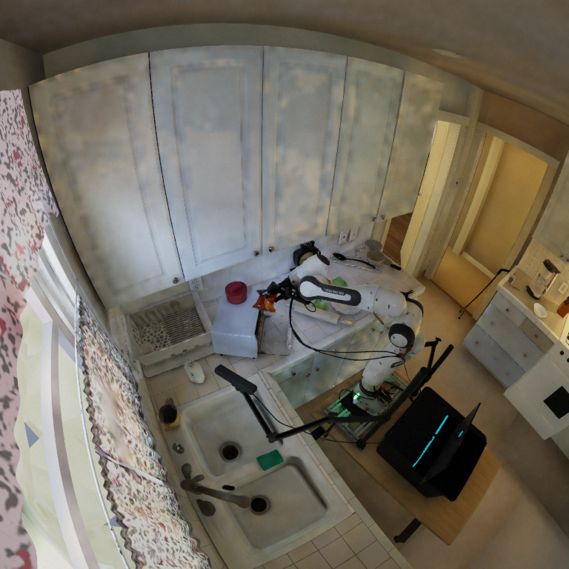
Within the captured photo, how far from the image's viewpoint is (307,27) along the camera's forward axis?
89.7 cm

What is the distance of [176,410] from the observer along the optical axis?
1137 mm

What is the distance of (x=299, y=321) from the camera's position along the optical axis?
1.658 m

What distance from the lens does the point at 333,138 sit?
109.2 cm

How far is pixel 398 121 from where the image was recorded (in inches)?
47.11

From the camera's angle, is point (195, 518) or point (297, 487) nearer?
point (195, 518)

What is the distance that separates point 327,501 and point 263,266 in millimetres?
1405

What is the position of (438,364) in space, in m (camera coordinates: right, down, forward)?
(0.778, 0.407, 1.238)

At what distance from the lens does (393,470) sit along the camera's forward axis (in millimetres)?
1165

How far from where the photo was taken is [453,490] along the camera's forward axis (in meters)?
0.863

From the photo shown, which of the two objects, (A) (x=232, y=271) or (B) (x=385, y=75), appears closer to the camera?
(B) (x=385, y=75)

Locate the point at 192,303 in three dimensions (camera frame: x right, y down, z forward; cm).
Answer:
(-56.0, 11.5, 164.3)

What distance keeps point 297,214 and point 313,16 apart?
34.27 inches

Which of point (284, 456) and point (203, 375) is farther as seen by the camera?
point (203, 375)

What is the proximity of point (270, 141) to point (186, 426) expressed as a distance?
1.333 m

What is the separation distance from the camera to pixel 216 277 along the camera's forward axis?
5.447 feet

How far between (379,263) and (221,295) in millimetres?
1189

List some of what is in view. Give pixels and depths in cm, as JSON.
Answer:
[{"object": "white dish rack", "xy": [147, 359], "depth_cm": 129.1}, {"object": "red bag", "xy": [263, 304], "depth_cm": 136.8}, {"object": "cabinet door", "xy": [305, 151], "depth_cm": 107.0}]
